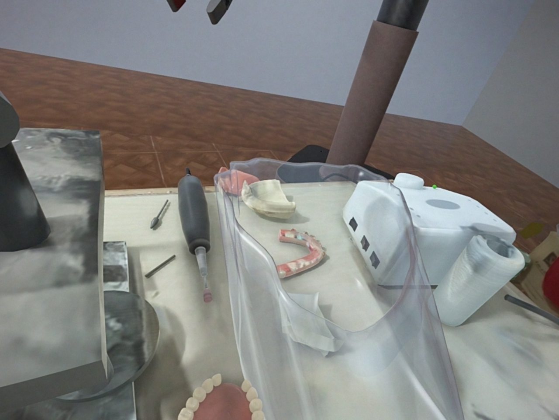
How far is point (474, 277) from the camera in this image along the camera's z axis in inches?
9.69

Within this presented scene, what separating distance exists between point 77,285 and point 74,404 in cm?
11.7

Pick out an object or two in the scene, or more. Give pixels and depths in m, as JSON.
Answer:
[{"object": "grey rotary handpiece", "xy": [196, 208], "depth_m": 0.296}, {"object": "whitish hollow cylinder", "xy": [486, 255], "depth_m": 0.235}]

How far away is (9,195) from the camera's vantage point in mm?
92

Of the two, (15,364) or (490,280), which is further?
(490,280)

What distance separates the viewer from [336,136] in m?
1.218

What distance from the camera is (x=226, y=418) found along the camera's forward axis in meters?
0.184

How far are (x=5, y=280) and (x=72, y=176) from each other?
0.067 metres

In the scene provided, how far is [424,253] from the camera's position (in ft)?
0.879

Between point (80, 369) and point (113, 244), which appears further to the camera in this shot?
point (113, 244)

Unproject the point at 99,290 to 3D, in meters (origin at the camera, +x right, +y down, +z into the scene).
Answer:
(-0.058, 0.026, 0.095)

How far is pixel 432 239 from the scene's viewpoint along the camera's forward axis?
0.842 feet

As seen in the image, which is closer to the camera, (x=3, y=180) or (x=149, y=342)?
(x=3, y=180)

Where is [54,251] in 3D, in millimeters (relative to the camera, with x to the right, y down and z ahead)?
(-77, 14, 103)

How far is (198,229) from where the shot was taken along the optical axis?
0.277m

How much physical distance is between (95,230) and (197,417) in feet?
0.420

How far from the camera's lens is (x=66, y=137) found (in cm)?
17.5

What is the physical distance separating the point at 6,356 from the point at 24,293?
19 mm
